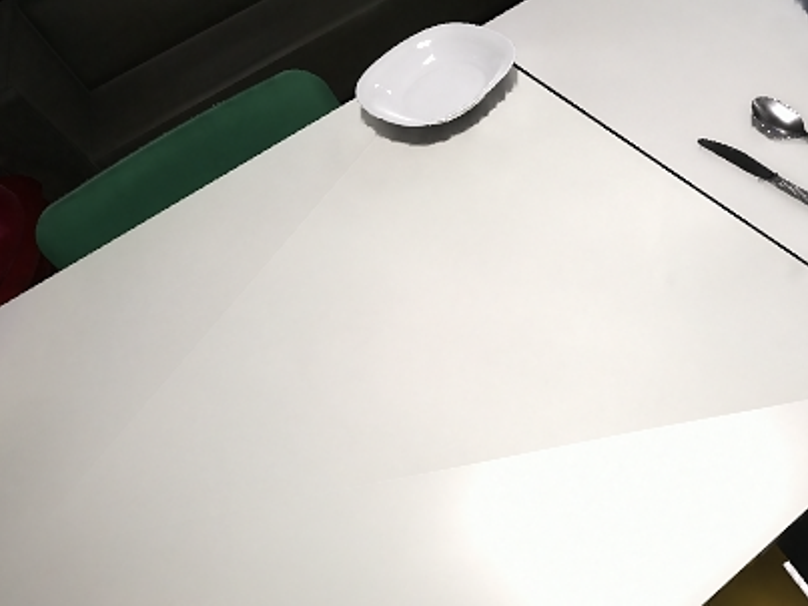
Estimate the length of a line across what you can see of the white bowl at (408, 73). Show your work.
True size ≈ 21.2 cm
Edges: (375, 116), (498, 33)
Size in the image = √((498 - 375)² + (116 - 33)²) = 148 px
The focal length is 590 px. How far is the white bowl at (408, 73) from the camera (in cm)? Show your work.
Depth = focal length × true size / size in the image = 590 × 21.2 / 148 = 84.5 cm
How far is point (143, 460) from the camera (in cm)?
57.2
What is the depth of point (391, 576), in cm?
44.8
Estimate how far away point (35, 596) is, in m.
0.51
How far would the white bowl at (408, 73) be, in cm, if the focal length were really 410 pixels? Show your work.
Depth = focal length × true size / size in the image = 410 × 21.2 / 148 = 58.7 cm
